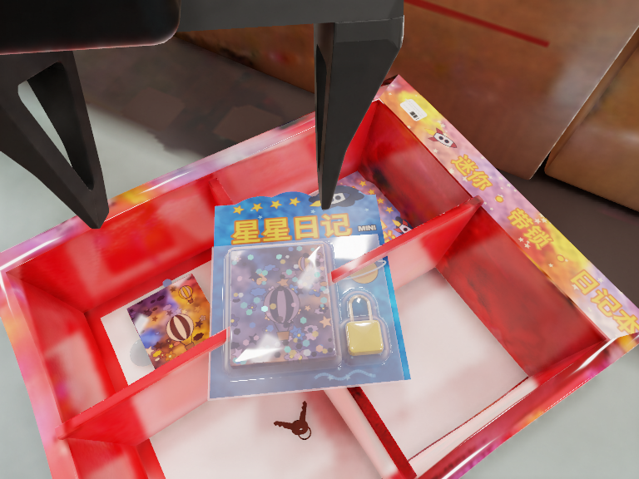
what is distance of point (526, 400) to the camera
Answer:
Somewhere near 21.9 cm.
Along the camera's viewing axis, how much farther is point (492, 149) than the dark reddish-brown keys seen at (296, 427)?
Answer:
By about 10.1 cm.
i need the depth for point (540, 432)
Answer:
The camera is 29.7 cm from point (540, 432).
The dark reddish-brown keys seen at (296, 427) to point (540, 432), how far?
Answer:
About 16.3 cm apart.
